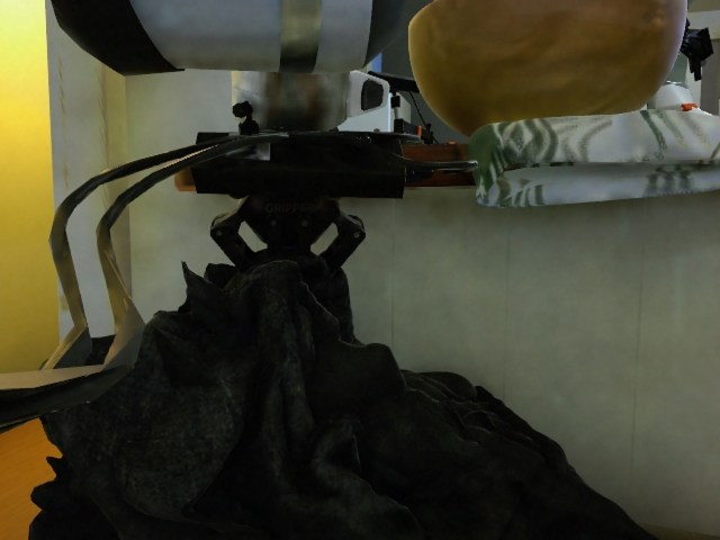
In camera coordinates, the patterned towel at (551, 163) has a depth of 46 centimeters.
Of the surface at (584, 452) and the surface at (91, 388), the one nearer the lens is the surface at (91, 388).
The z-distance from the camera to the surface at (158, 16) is 27 centimeters.
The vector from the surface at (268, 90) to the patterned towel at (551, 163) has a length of 24 centimeters.
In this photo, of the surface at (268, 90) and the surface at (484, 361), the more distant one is the surface at (484, 361).
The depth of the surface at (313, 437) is 41 centimeters.
